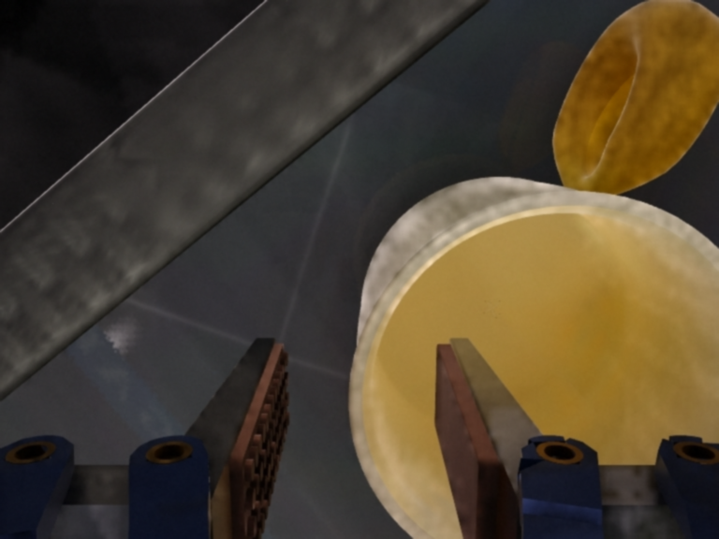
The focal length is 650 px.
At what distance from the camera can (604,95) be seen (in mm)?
176

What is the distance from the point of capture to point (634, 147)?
5.60 inches

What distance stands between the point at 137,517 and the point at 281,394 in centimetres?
6.2

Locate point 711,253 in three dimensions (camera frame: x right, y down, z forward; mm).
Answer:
(73, -3, 134)

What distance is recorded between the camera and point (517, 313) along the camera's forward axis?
215mm

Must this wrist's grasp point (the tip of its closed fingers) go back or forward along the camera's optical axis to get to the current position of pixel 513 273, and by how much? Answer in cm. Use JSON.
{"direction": "forward", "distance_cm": 6.4}

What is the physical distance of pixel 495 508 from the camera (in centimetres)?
9.6

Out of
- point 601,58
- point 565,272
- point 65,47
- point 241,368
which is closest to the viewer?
point 241,368

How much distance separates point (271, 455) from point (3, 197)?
1.801 ft

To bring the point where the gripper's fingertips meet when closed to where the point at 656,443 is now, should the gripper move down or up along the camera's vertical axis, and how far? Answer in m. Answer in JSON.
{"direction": "down", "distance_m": 0.019}

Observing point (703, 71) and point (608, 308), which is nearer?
point (703, 71)

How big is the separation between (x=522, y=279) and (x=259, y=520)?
132 millimetres

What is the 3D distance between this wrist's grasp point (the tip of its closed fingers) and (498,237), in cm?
8.4

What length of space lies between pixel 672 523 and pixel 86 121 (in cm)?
56.9

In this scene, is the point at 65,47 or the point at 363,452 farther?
the point at 65,47

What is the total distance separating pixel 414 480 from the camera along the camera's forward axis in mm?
163

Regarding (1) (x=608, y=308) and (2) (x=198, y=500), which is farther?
(1) (x=608, y=308)

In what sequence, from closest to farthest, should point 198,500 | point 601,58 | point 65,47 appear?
point 198,500 → point 601,58 → point 65,47

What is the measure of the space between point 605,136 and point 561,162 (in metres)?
0.015

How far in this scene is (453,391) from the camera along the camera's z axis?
0.120 metres

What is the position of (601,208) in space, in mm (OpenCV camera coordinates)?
(50, -13, 134)

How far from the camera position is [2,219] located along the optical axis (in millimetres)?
575

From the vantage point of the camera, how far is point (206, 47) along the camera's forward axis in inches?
21.37

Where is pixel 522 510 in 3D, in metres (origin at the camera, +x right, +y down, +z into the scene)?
(0.019, 0.028, 0.075)

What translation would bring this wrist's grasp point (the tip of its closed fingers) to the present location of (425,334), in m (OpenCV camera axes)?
(0.021, -0.005, 0.068)

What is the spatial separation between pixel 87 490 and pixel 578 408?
0.541 feet

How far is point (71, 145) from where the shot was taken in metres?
0.561
